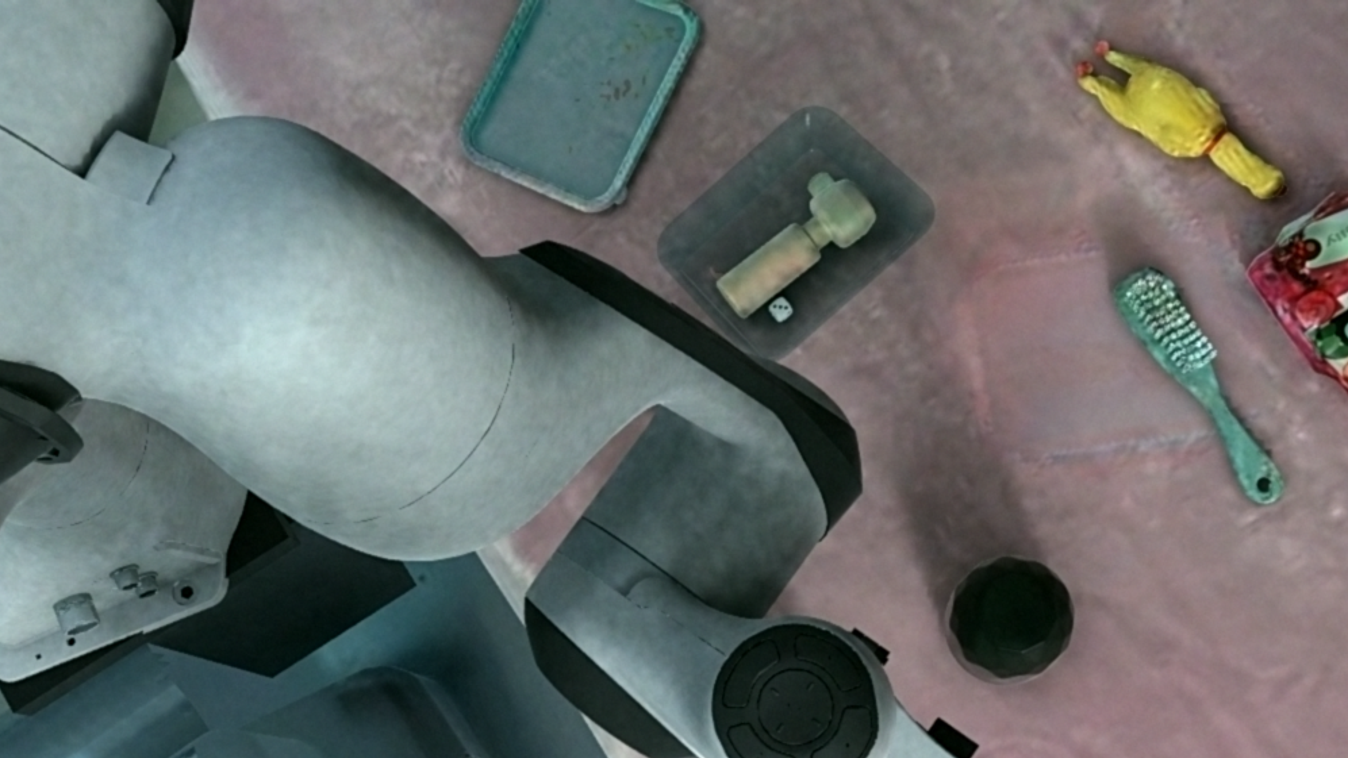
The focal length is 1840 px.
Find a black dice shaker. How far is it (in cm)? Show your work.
Location: (997, 608)
Edges: (962, 667), (1055, 573)
Apparent size = √((1055 - 962)² + (667 - 573)²) = 132 px
Real size ≈ 8.2 cm
Distance = focal length · real size / apparent size = 1840 · 8.2 / 132 = 114.3 cm
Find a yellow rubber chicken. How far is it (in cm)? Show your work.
Location: (1152, 93)
Edges: (1167, 152), (1206, 90)
Apparent size = √((1206 - 1167)² + (152 - 90)²) = 73 px
Real size ≈ 4.7 cm
Distance = focal length · real size / apparent size = 1840 · 4.7 / 73 = 118.5 cm
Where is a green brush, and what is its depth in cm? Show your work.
Location: (1182, 360)
Edges: (1131, 274), (1273, 501)
Apparent size = √((1273 - 1131)² + (501 - 274)²) = 268 px
Real size ≈ 16.5 cm
Distance = focal length · real size / apparent size = 1840 · 16.5 / 268 = 113.3 cm
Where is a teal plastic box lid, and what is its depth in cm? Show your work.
Location: (556, 103)
Edges: (500, 47), (658, 118)
Apparent size = √((658 - 500)² + (118 - 47)²) = 173 px
Real size ≈ 11.6 cm
Distance = focal length · real size / apparent size = 1840 · 11.6 / 173 = 123.4 cm
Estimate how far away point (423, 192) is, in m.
1.201
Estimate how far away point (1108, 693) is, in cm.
111.7
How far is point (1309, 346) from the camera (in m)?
1.112
